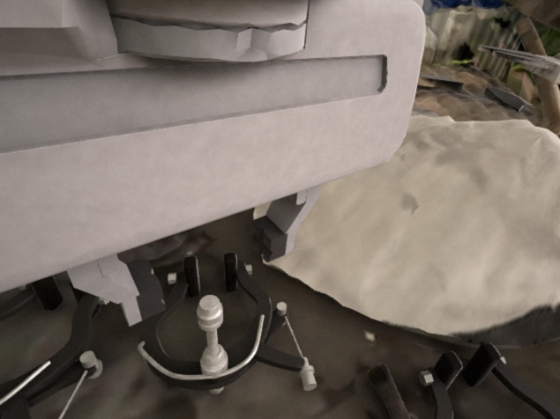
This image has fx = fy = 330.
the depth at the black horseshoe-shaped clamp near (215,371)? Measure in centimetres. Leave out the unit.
21.1
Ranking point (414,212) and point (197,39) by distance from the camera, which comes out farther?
point (414,212)
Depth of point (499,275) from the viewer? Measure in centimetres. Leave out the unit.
24.5
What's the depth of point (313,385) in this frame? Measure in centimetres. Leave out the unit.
21.8
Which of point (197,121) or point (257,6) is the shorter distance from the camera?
point (257,6)
